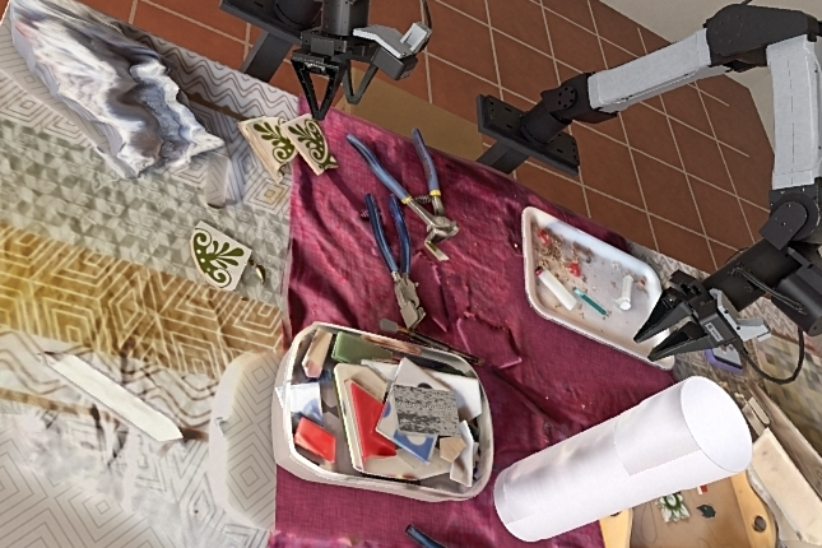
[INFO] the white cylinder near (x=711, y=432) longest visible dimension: 27.7 cm.
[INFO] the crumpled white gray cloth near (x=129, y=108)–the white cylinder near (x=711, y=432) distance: 69.8 cm.
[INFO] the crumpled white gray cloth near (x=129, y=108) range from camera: 84.8 cm.
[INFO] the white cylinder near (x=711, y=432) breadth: 8.5 cm.
